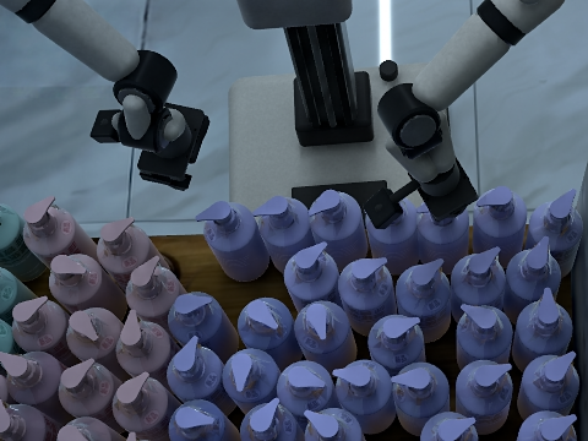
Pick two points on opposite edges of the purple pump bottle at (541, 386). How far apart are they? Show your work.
Physical size ≈ 8.5 cm
Endpoints: (519, 389), (579, 382)
Size in the image = sqrt((579 - 519)^2 + (389 - 382)^2) = 60 px
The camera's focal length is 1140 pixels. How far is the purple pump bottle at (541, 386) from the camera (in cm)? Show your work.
Depth = focal length * physical size / size in the image = 1140 * 8.5 / 60 = 161.5 cm
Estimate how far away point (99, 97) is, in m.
2.70
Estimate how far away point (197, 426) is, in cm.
157.4
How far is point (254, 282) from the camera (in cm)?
185.2
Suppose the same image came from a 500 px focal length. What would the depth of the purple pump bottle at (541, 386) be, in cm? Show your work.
Depth = focal length * physical size / size in the image = 500 * 8.5 / 60 = 70.8 cm
